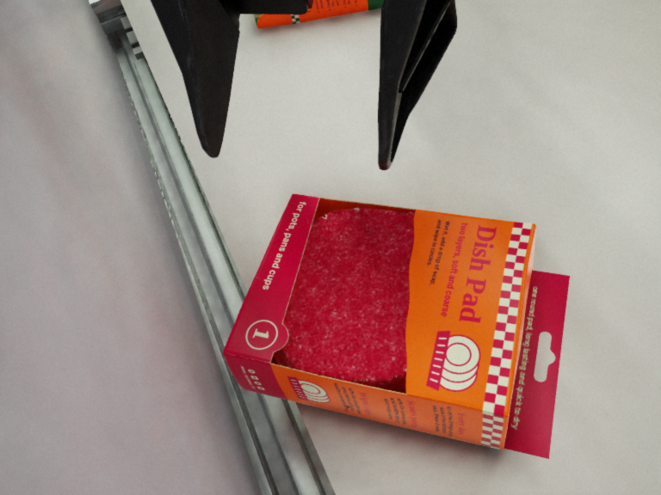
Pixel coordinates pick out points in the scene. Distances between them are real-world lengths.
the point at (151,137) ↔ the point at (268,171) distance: 179 mm
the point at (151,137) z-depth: 554 mm
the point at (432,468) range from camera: 287 mm
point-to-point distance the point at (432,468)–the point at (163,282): 160 mm
